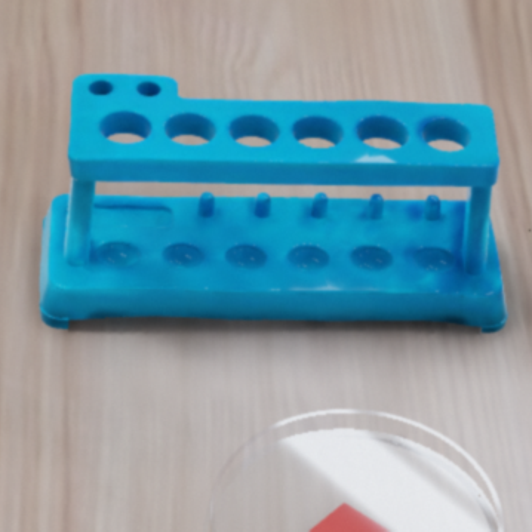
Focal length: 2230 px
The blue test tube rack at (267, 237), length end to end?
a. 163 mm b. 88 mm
a
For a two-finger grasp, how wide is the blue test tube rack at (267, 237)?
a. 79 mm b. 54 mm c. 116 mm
a
